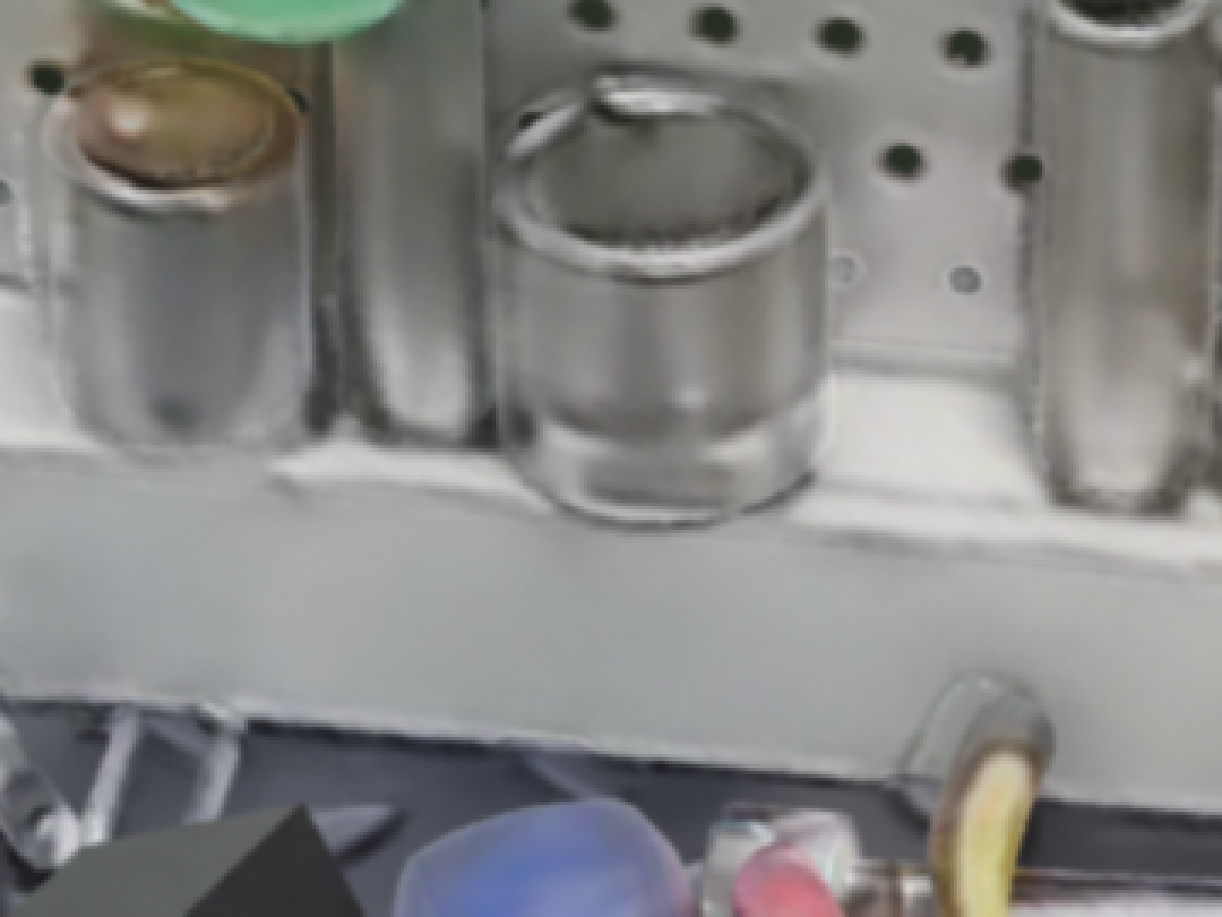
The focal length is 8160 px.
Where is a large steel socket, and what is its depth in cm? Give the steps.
Location: (711, 320)
Opposite edges: (661, 88), (661, 522)
Apparent size = 522 - 88 = 434 px
Physical size ~ 5.4 cm
Depth = focal length * physical size / apparent size = 8160 * 5.4 / 434 = 101.5 cm
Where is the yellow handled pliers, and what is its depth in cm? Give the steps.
Location: (965, 867)
Opposite edges: (940, 794), (1024, 819)
Apparent size = sqrt((1024 - 940)**2 + (819 - 794)**2) = 88 px
Physical size ~ 1.0 cm
Depth = focal length * physical size / apparent size = 8160 * 1.0 / 88 = 92.7 cm
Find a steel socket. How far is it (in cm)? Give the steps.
Location: (168, 286)
Opposite edges: (167, 58), (187, 444)
Apparent size = sqrt((187 - 167)**2 + (444 - 58)**2) = 387 px
Physical size ~ 4.7 cm
Depth = focal length * physical size / apparent size = 8160 * 4.7 / 387 = 99.1 cm
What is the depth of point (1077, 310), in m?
0.98
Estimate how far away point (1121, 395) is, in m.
0.98
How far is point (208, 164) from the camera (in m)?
1.01
